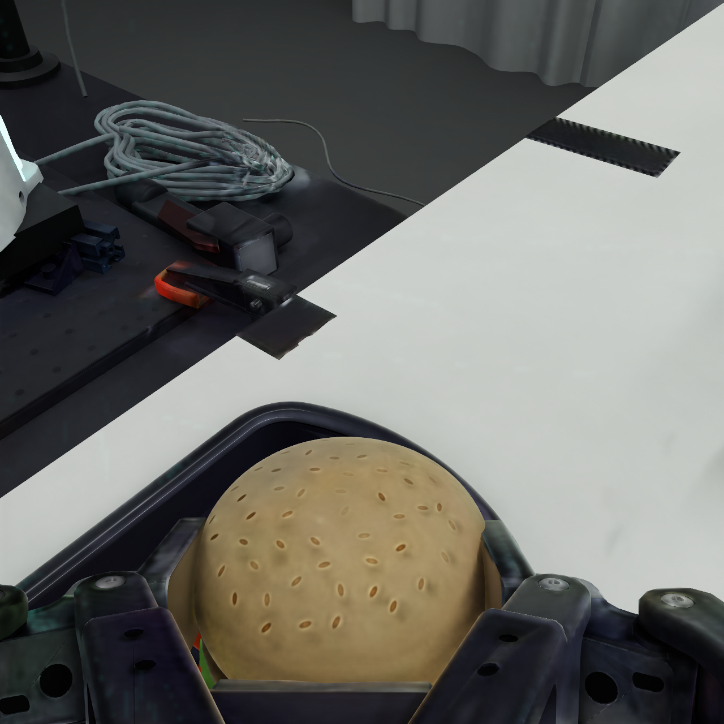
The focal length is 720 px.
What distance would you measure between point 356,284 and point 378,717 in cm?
38.0

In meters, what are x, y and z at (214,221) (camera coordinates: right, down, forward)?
(-0.106, -0.101, 0.519)

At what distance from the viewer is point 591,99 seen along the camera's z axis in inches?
25.59

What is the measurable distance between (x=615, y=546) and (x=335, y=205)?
14.98 inches

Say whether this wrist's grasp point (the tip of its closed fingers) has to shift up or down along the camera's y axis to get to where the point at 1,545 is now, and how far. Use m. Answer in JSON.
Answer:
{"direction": "down", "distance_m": 0.037}

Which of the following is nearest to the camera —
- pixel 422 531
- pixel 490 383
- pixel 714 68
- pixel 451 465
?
pixel 422 531

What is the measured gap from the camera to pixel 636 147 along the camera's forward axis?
1.914 ft

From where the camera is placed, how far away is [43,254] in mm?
495

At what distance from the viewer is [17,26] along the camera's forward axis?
0.773 meters

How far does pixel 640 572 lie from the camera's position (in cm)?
30.9

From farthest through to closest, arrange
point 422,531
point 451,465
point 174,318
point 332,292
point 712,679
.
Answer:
point 174,318, point 332,292, point 451,465, point 422,531, point 712,679

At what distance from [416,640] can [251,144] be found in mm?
532

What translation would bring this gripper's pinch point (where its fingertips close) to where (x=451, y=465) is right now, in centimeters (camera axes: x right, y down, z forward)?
(4.9, 0.6, 17.9)

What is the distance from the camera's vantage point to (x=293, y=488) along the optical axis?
155 millimetres

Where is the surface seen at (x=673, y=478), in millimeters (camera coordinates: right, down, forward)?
(149, 55, 345)

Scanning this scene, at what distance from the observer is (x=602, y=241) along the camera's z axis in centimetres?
48.8

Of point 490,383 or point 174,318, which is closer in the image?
point 490,383

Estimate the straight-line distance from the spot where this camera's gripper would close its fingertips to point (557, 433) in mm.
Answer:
220

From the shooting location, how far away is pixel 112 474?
350 millimetres

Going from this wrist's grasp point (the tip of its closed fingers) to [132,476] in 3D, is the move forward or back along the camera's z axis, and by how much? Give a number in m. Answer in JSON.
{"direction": "forward", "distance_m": 0.177}

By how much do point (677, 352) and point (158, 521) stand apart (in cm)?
29.3

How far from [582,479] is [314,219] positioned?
1.091ft

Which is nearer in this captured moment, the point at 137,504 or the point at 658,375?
the point at 137,504

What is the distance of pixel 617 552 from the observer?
0.316m

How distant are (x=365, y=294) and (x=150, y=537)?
20.6 centimetres

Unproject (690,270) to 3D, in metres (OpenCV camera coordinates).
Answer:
(0.211, -0.059, 0.465)

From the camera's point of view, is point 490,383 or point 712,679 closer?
point 712,679
